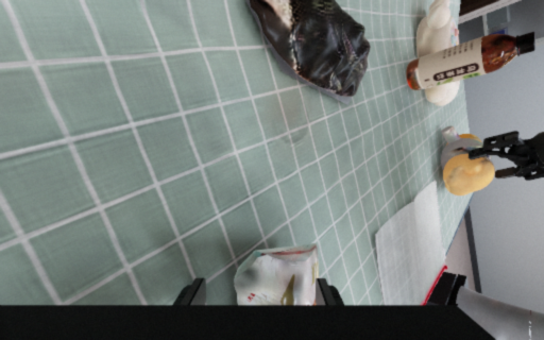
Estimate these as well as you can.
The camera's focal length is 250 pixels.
* **camera range to the mesh zipper bag at x=406, y=232:** 0.502m
* **camera range to the brown tea bottle at x=460, y=55:** 0.454m
* **camera range to the black crumpled bag at x=325, y=45:** 0.293m
* **camera range to the orange toy at x=473, y=174:** 0.583m
* **camera range to the spot at x=28, y=244:** 0.145m
* **camera range to the spot at x=414, y=53:** 0.574m
* **distance from camera to the spot at x=347, y=276:** 0.363m
* **the spot at x=74, y=118 or the spot at x=487, y=158 in front:** the spot at x=74, y=118
